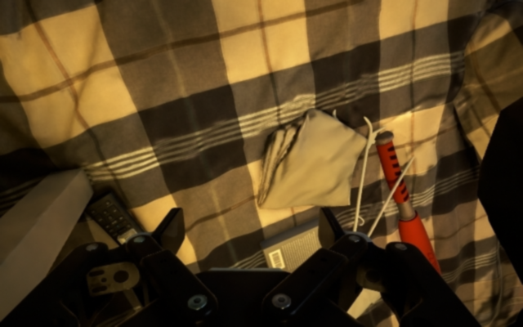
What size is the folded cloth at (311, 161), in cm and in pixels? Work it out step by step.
True size: about 20.4 cm
Endpoints: (301, 205), (323, 112)
Apparent size = sqrt((323 - 301)^2 + (205 - 112)^2) = 96 px
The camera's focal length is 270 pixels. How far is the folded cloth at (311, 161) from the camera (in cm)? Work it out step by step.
Distance from the camera = focal length * true size / apparent size = 270 * 20.4 / 96 = 57.4 cm
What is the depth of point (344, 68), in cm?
51.5
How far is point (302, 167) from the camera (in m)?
0.529
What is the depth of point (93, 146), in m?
0.427
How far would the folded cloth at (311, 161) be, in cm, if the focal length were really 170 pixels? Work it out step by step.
Distance from the camera = focal length * true size / apparent size = 170 * 20.4 / 96 = 36.1 cm
